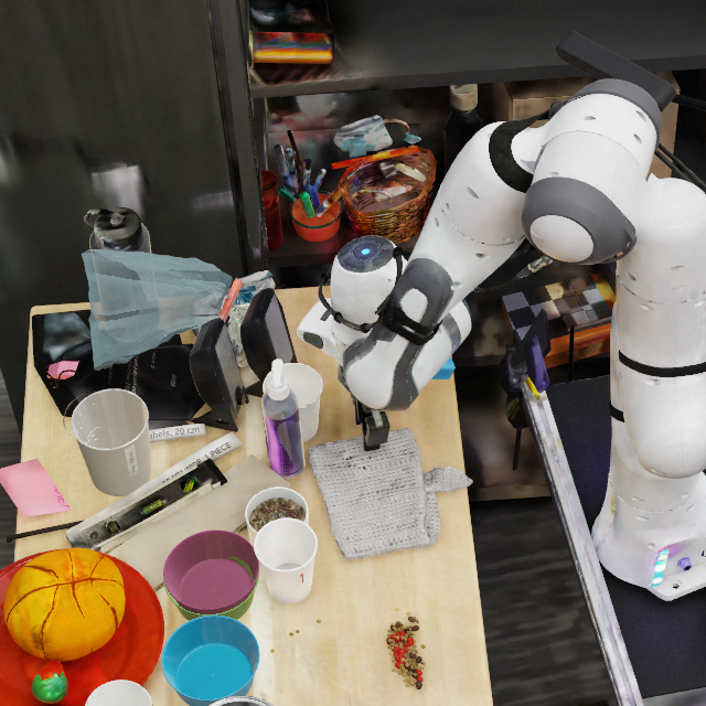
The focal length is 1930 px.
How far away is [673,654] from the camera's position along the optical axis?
2.387 metres

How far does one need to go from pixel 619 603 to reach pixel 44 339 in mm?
872

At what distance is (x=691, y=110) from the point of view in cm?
329.8

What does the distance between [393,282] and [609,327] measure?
1.100 m

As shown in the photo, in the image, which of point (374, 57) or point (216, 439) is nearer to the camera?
point (216, 439)

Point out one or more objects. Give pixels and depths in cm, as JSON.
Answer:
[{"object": "pump bottle", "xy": [282, 453], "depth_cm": 249.8}, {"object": "pink sticky note", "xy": [34, 480], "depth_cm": 255.4}, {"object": "red-green toy", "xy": [45, 692], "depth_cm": 230.6}, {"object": "wicker basket", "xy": [374, 201], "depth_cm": 318.4}, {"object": "orange pumpkin", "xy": [76, 583], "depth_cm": 233.0}, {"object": "black speaker", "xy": [226, 403], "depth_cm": 254.7}]

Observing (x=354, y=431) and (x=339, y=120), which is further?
(x=339, y=120)

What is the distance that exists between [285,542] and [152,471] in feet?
0.796

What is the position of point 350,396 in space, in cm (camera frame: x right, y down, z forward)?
(-0.4, 6.0, 263.1)

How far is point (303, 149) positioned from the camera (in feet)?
10.771

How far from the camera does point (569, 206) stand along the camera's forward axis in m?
1.919

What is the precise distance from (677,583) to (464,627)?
0.277 meters

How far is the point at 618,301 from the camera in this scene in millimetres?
2103

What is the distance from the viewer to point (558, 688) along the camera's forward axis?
343.7 centimetres

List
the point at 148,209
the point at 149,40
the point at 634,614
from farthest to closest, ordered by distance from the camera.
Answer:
the point at 148,209
the point at 149,40
the point at 634,614

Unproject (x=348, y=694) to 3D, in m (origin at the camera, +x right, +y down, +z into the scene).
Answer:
(-0.006, 0.414, 2.334)

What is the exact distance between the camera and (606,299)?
3.358 meters

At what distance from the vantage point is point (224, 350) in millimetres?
2513
